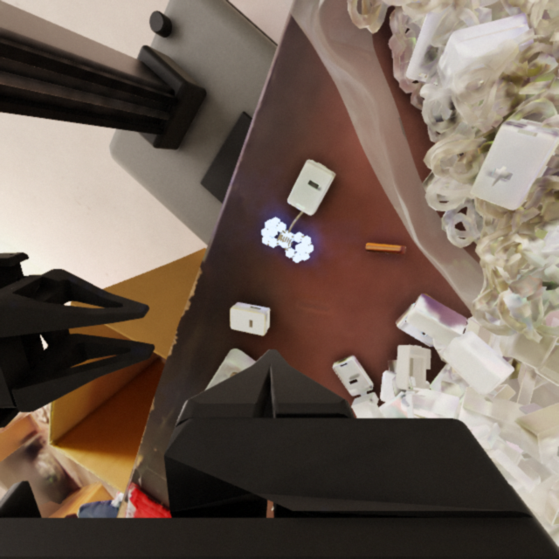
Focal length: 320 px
[request] In terms of depth, which comes first from the camera: the white battery box located at (314,171) or the shut box located at (529,161)?
[reply] Comparing the white battery box located at (314,171) and the shut box located at (529,161), the smaller distance from the camera belongs to the shut box.
[request] between the point at (466,334) and the point at (248,319) which is further from camera
[reply] Between the point at (248,319) and the point at (466,334), the one that lies farther from the camera is the point at (248,319).
[request] Tell me the distance from the camera to the point at (396,389).
[reply] The camera sees the point at (396,389) at a depth of 200 mm.
[request] Camera-wise, the point at (217,60) or the point at (35,353), which is closer?
[reply] Between the point at (35,353) and the point at (217,60), the nearer to the camera turns out to be the point at (35,353).
[request] depth from camera for the point at (191,27)
[reply] The distance from the camera to the point at (191,27) comes out to 679 mm.
[request] Work out how far the point at (500,31) is from the camera's viewpoint.
[reply] From the viewpoint of this photo, the point at (500,31) is 121 mm away.
[request] Measure how far the shut box located at (529,161) and the white battery box located at (314,171) are from each other.
[reply] Straight-line distance, the shut box located at (529,161) to the white battery box located at (314,171): 103 mm.
